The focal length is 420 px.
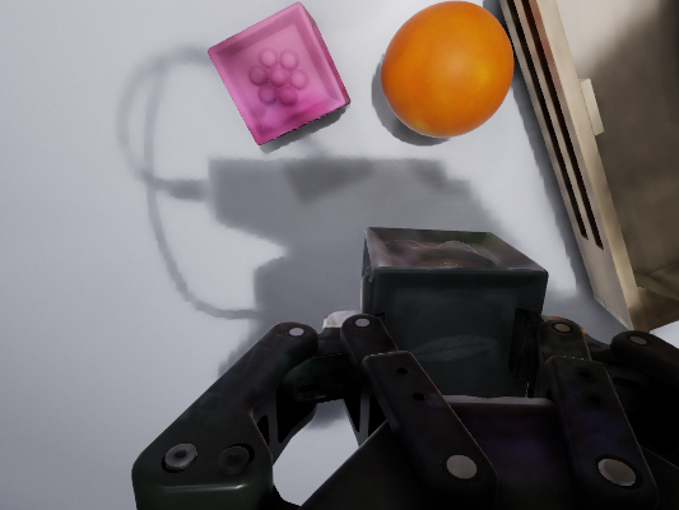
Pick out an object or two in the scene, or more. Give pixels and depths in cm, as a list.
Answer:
- orange fruit (449, 51): 20.1 cm

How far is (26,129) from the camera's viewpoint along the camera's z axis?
30.0 centimetres

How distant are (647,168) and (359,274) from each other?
21.0cm

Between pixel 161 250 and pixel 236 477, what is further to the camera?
pixel 161 250

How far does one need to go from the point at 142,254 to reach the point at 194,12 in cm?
17.2

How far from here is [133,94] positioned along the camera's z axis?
28.7cm

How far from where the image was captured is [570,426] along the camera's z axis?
0.078 m

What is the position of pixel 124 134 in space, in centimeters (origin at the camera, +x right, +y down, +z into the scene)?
(-14.6, -8.2, 29.7)

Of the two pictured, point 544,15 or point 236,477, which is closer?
point 236,477

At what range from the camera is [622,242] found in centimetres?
24.6

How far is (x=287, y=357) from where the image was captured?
0.107 metres

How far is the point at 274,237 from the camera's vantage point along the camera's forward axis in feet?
1.039

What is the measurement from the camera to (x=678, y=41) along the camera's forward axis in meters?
0.248

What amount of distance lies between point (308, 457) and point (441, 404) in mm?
349

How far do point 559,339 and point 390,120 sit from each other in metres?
0.204

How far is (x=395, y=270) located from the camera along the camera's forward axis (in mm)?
128

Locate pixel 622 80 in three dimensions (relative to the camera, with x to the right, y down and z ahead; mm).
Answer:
(177, -109, 258)

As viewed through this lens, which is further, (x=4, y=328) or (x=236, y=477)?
(x=4, y=328)
